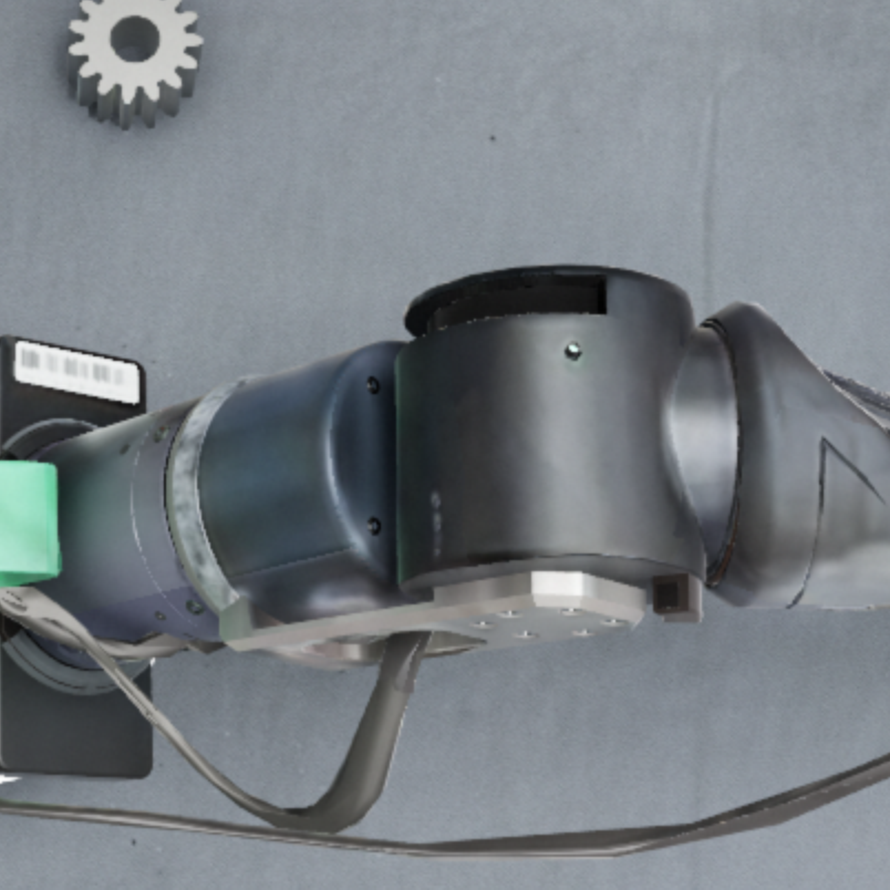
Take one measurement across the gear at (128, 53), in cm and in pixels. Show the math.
Physical size: about 4.1 cm
Endpoints: (68, 44), (198, 64)
Apparent size = sqrt((198 - 68)^2 + (64 - 44)^2) = 132 px
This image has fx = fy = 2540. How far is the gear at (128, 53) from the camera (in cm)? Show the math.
Distance from the camera = focal length * physical size / apparent size = 2540 * 4.1 / 132 = 78.9 cm
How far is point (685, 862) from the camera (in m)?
0.76
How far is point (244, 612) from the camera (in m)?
0.56
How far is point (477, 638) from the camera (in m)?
0.54
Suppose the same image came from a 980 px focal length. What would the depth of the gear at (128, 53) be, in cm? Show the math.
Distance from the camera = focal length * physical size / apparent size = 980 * 4.1 / 132 = 30.4 cm
